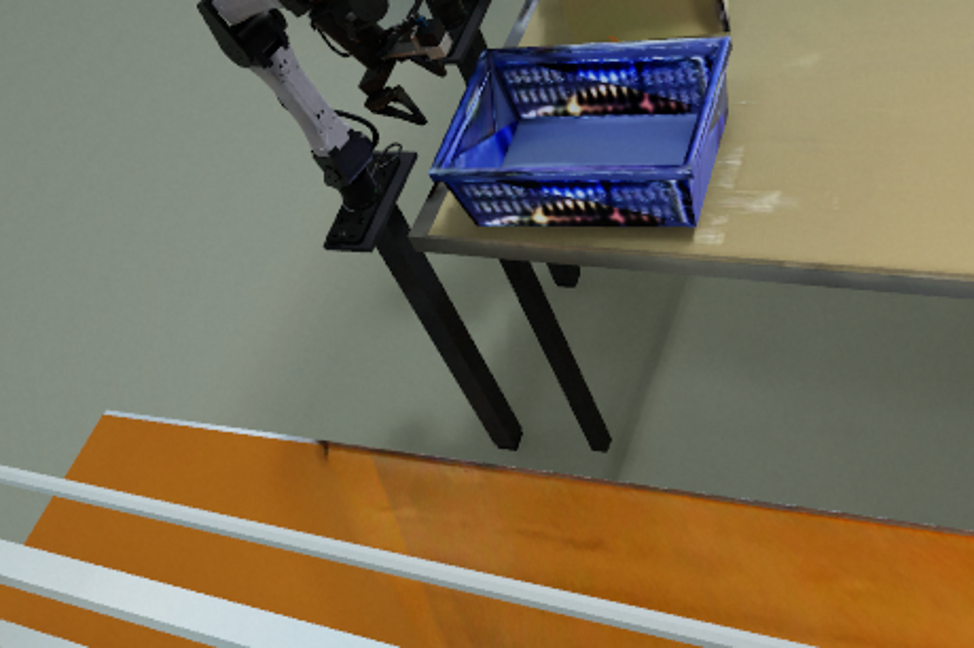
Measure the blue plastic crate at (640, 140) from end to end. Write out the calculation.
Real size ≈ 43.6 cm
Edges: (447, 131), (723, 131)
Apparent size = 723 − 447 = 276 px
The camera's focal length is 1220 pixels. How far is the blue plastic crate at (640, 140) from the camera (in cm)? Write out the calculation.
Distance = focal length × real size ÷ apparent size = 1220 × 43.6 ÷ 276 = 192.7 cm
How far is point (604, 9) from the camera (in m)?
2.133
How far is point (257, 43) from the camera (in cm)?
184.8
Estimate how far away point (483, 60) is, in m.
2.041
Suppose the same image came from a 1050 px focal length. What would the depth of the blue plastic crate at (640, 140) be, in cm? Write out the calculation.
Distance = focal length × real size ÷ apparent size = 1050 × 43.6 ÷ 276 = 165.9 cm
